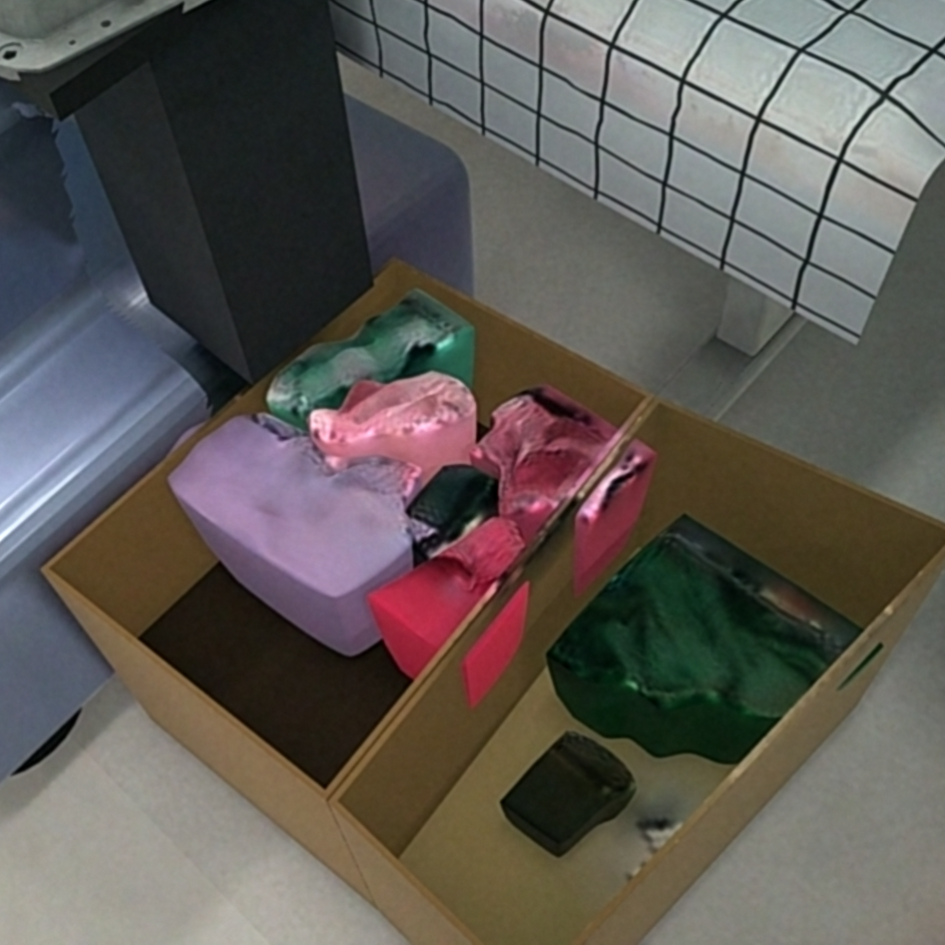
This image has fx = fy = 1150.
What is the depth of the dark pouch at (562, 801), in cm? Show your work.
Physical size ≈ 9.7 cm
Edges: (528, 837), (612, 752)
Size in pixels = √((612 − 528)² + (837 − 752)²) = 120 px
Depth = focal length × physical size / size in pixels = 1150 × 9.7 / 120 = 93.0 cm
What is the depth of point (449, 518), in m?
0.900
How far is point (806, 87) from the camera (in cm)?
58.4
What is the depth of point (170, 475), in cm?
96.0
